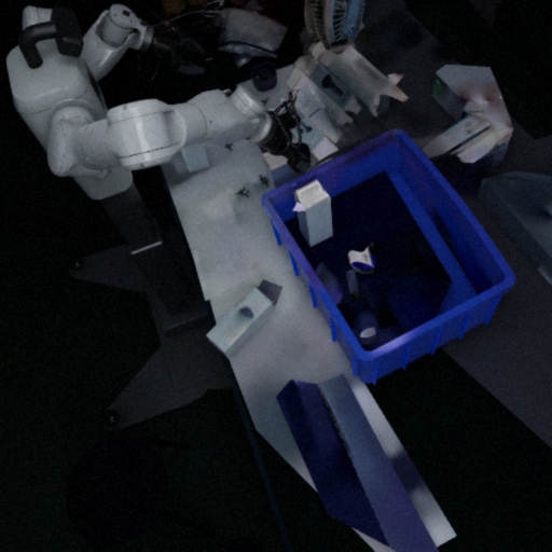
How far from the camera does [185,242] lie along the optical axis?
174.0 cm

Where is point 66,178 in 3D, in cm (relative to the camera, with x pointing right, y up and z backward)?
(-104.3, 48.5, -288.4)

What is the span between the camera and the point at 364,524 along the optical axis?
1.319 m

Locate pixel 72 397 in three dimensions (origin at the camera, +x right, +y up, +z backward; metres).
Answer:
(-0.820, -0.489, -2.339)

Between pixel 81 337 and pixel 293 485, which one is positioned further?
pixel 81 337

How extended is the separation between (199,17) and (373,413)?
1571 millimetres

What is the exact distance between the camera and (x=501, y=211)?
63.13 inches

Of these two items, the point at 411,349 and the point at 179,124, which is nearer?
the point at 179,124

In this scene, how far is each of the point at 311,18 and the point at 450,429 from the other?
4.432 feet

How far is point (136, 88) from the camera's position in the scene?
206.8 cm

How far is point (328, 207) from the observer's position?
150.1 centimetres

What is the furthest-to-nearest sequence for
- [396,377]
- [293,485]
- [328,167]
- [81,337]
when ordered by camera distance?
[81,337], [328,167], [396,377], [293,485]

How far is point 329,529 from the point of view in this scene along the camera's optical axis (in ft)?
4.355

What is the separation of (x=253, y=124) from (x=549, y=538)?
3.642 ft

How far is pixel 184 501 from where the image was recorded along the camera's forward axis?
6.896 feet

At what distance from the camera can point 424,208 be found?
168.3 cm

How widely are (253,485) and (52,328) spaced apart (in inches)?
43.54

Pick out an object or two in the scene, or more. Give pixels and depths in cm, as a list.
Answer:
- blue plastic crate (481,270): 146.1 cm
